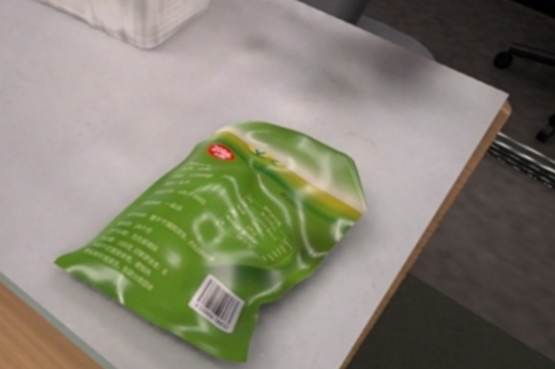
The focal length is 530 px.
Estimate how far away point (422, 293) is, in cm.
117.4
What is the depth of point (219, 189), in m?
0.392
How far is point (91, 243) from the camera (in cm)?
38.1
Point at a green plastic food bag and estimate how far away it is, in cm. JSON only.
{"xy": [203, 261], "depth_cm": 36.4}
